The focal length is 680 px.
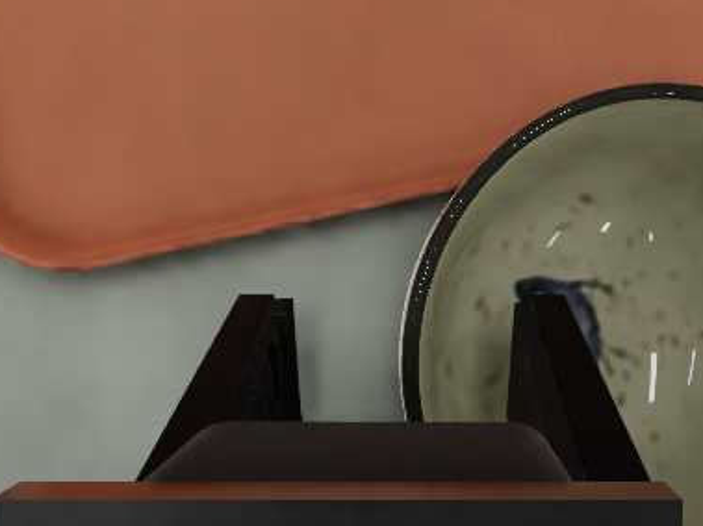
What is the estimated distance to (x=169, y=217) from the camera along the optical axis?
7.02 inches

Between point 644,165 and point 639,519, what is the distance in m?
0.159

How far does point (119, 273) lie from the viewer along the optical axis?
0.592 feet

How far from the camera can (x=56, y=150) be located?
17.6 cm

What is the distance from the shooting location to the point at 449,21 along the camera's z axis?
18.5 centimetres

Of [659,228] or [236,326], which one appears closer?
[236,326]

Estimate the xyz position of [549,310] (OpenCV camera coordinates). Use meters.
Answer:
(0.036, 0.008, 0.119)

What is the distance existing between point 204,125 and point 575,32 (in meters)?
0.105

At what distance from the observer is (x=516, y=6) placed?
18.6 cm

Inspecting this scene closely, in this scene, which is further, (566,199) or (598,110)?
(566,199)

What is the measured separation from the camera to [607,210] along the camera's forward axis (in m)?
0.179

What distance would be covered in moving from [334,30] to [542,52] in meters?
0.058

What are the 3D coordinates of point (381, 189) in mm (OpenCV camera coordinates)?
(8, -19, 177)

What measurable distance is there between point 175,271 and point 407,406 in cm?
8.0

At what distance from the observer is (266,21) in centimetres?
18.0

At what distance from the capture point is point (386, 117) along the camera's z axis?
0.183 metres

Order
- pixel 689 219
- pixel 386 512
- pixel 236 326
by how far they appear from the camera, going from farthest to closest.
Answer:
1. pixel 689 219
2. pixel 236 326
3. pixel 386 512

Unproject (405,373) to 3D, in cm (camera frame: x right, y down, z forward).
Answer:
(1.1, 2.1, 12.9)

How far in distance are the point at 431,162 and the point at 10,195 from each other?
0.105m

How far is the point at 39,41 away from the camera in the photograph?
175 millimetres

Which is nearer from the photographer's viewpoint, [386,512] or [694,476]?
[386,512]

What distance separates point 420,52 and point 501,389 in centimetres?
9.4

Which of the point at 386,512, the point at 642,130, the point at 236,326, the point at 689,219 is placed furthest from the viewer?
the point at 689,219
